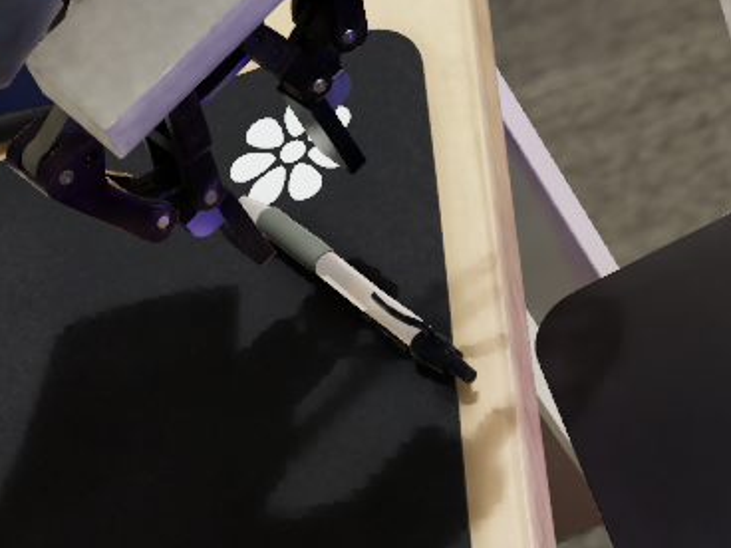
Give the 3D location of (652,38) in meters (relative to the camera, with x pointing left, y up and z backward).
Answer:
(-0.202, 0.166, -2.222)

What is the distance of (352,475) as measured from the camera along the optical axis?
1087 millimetres

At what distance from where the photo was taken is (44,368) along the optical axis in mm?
1180

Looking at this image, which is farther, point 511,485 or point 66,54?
point 511,485

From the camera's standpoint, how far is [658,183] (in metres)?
2.140

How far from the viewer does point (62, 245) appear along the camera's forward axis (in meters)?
1.216

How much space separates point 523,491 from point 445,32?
22.2 cm

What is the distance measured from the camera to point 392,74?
119.6 cm

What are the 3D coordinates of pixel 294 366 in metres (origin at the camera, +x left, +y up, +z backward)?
(0.025, -0.033, -1.128)

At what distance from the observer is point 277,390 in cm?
112.5

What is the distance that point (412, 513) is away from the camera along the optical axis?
106.6 cm

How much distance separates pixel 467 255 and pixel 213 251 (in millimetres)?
106

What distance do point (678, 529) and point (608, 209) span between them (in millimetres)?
1093

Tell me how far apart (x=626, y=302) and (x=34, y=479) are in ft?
0.737

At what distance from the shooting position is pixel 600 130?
7.188ft
